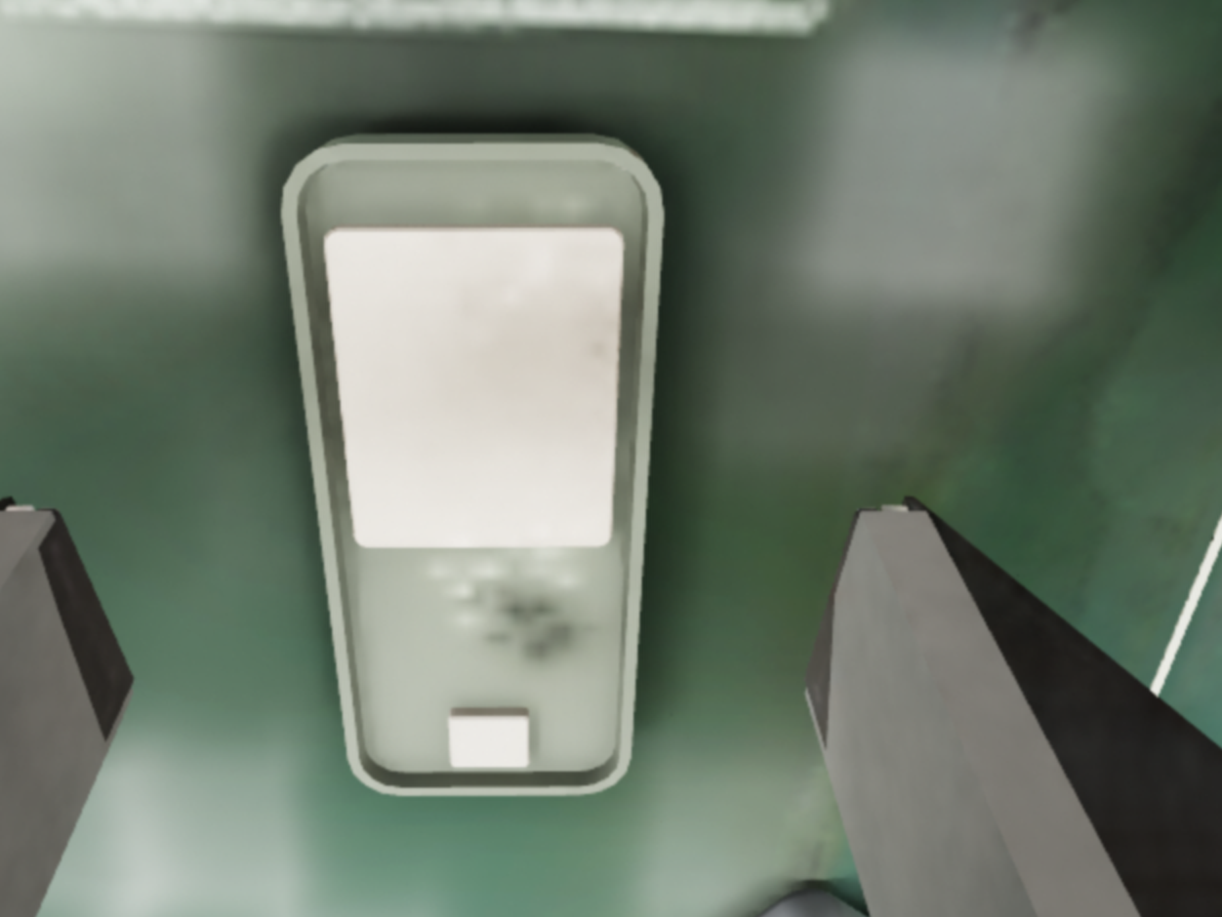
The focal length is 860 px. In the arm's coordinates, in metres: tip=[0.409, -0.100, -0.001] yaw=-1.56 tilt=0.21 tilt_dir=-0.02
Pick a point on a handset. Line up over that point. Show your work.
Handset: at (519, 669)
Spot straight below the gripper: (484, 409)
Error right in the image ≈ 0.004 m
Error up in the image ≈ -0.050 m
Image right, in the arm's axes = (cos(yaw), sin(yaw)) = (cos(-1.56), sin(-1.56)) = (0.011, -1.000)
Image up, in the arm's axes = (-sin(yaw), cos(yaw)) = (1.000, 0.011)
Move = error right · image right + error up · image up = 0.004 · (0.011, -1.000) + (-0.050) · (1.000, 0.011) = (-0.050, -0.005) m
Target = tip + move = (0.409, -0.100) + (-0.050, -0.005) = (0.359, -0.105) m
Distance to move = √((-0.050)² + (-0.005)²) = 0.050 m
Lined up to begin with (within 0.02 m)? 0.050 ≥ 0.02, so no
